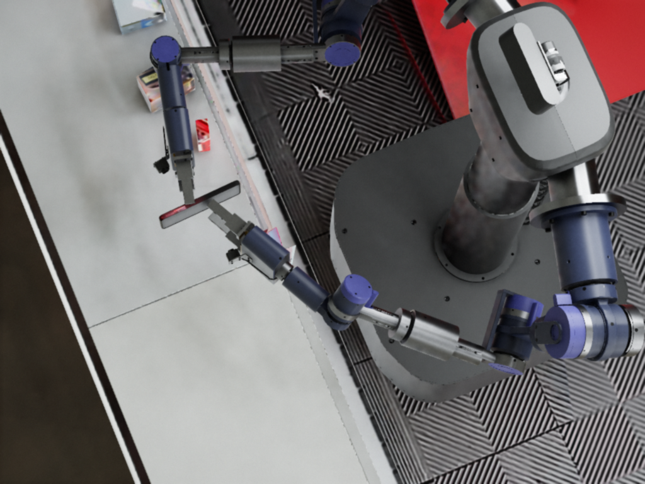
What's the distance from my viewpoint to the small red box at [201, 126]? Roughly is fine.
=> 15 feet
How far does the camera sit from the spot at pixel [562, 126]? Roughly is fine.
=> 14 feet
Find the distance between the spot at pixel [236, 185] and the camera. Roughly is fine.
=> 15 feet
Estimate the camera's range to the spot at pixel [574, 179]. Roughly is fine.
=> 14 feet
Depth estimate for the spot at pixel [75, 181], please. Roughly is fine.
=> 16 feet
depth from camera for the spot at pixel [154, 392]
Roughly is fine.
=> 15 feet
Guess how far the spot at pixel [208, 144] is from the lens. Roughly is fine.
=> 15 feet
